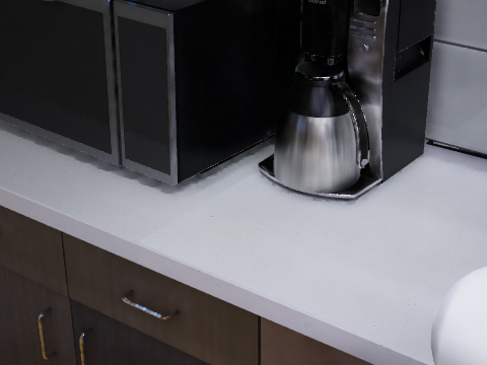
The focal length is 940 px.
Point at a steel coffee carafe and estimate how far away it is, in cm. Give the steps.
Position in the image: (326, 139)
Endpoints: (321, 81), (321, 191)
Apparent span = 191 - 81 = 110 px
True span ≈ 18.8 cm
Distance from the camera = focal length × true span / apparent span = 940 × 18.8 / 110 = 160.7 cm
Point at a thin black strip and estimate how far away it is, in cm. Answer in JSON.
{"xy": [470, 152], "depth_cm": 176.8}
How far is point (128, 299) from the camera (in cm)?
153.6
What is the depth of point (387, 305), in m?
1.322
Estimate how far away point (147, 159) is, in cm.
160.2
